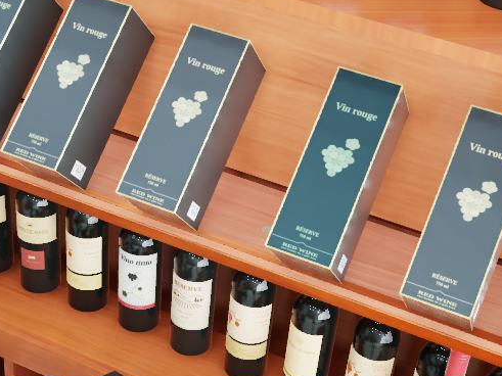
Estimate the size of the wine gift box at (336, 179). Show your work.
True span ≈ 27.7 cm
Endpoints: (301, 268), (378, 76)
Span in pixels = √((378 − 301)² + (268 − 76)²) = 207 px
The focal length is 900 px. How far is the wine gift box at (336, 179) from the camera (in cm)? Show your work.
Distance from the camera = focal length × true span / span in pixels = 900 × 27.7 / 207 = 120.4 cm
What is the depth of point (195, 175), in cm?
123.2
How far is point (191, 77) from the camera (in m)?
1.255
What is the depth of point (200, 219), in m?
1.298
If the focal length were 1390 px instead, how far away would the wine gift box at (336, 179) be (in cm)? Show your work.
Distance from the camera = focal length × true span / span in pixels = 1390 × 27.7 / 207 = 186.0 cm
